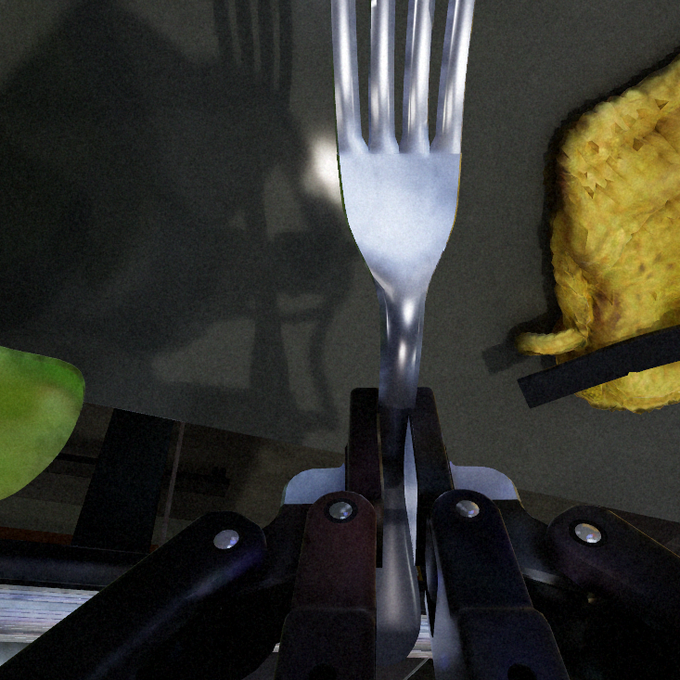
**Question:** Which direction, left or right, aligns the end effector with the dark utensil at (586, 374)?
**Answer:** right

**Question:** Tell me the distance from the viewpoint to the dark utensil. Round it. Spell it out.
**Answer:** twenty-six centimetres

